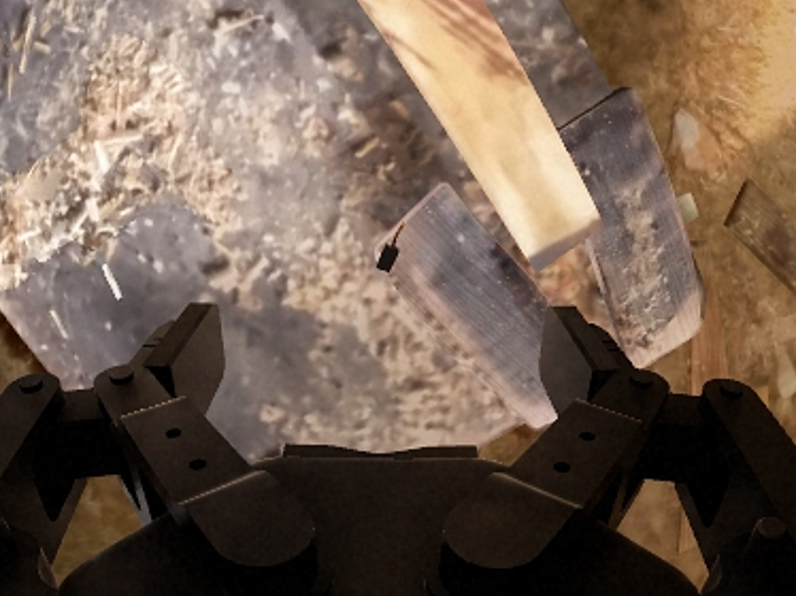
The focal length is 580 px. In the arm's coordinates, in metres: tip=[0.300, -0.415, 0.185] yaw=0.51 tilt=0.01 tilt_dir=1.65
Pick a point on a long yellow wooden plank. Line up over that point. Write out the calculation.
Long yellow wooden plank: pixel (456, 84)
Where the gripper would land: (382, 192)
Error right in the image ≈ 0.032 m
Error up in the image ≈ 0.063 m
Image right, in the arm's axes = (cos(yaw), sin(yaw)) = (cos(0.51), sin(0.51)) = (0.873, 0.488)
Image up, in the arm's axes = (-sin(yaw), cos(yaw)) = (-0.488, 0.873)
Move = error right · image right + error up · image up = 0.032 · (0.873, 0.488) + 0.063 · (-0.488, 0.873) = (-0.003, 0.071) m
New position = tip + move = (0.300, -0.415) + (-0.003, 0.071) = (0.297, -0.344) m
Distance to move = √((-0.003)² + 0.071²) = 0.071 m
Already lined up (within 0.02 m)? 0.071 ≥ 0.02, so no
